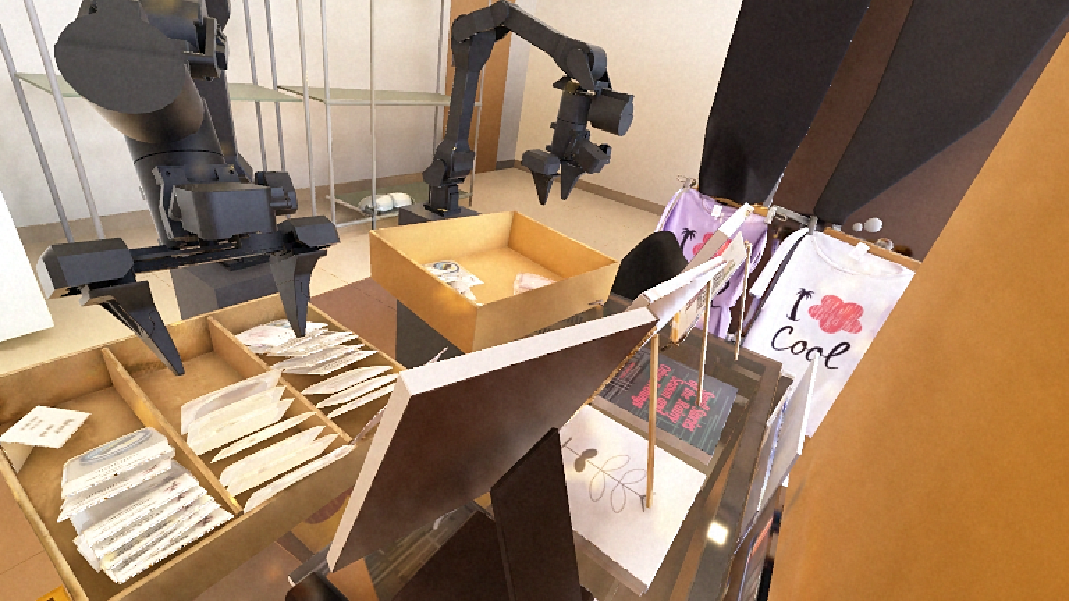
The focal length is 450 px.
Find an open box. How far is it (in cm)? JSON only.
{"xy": [499, 246], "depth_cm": 91.0}
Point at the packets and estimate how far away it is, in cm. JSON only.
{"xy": [319, 344], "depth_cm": 47.6}
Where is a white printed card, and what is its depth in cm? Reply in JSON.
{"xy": [43, 429], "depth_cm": 36.7}
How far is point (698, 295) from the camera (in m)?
0.683
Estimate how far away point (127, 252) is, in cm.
29.6
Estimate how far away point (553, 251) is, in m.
0.846
